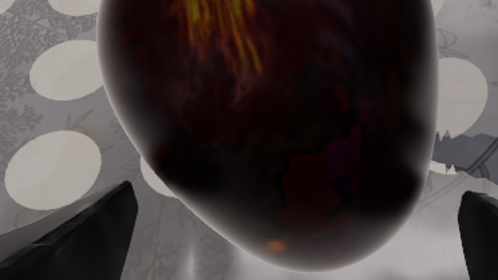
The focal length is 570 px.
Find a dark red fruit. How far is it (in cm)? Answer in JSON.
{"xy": [295, 40], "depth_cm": 9.6}
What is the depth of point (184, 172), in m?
0.109
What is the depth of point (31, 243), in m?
0.102
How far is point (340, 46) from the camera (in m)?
0.098
